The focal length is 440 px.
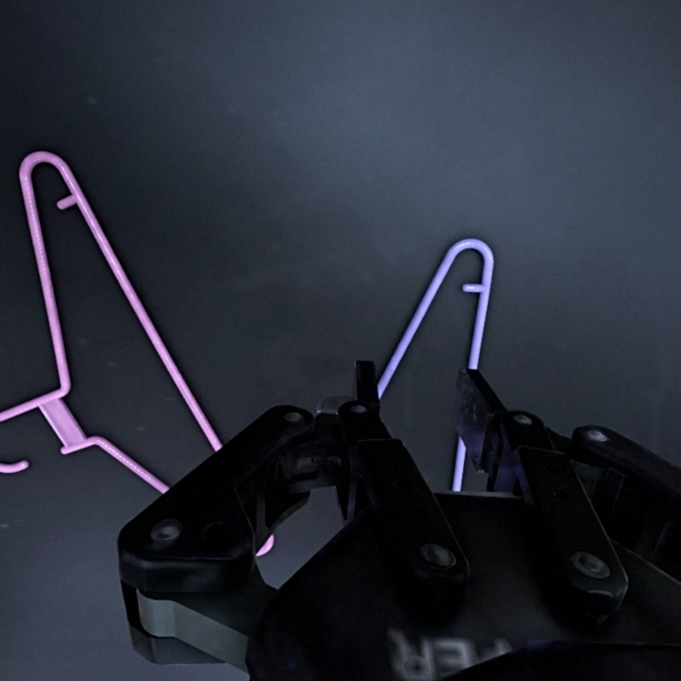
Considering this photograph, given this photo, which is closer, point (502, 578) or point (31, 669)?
point (502, 578)

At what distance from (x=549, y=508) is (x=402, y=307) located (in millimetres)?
282

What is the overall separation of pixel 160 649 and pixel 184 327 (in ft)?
1.005

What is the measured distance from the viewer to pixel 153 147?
1.064ft

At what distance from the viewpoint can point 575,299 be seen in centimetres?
36.2

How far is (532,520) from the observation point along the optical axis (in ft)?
0.292

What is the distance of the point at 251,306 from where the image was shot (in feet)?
1.184

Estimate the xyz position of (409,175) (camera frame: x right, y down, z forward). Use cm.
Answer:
(5.1, -12.4, 33.2)

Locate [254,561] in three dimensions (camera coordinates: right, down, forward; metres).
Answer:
(-0.016, 0.041, 0.083)

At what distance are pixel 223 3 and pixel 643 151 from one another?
0.317 metres

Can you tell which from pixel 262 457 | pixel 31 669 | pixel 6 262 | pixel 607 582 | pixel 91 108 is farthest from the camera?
pixel 31 669

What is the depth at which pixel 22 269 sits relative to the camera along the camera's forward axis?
35.0 centimetres

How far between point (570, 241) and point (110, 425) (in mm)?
415

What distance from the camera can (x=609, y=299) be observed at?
1.189 ft

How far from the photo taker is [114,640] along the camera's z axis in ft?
1.533

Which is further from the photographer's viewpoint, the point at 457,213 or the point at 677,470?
the point at 457,213

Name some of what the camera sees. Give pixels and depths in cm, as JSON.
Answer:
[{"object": "light purple coat hanger", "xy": [470, 242], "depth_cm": 33.9}, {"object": "pink clothes hanger", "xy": [74, 440], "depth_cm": 38.8}]

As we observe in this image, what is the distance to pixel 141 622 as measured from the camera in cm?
8.2
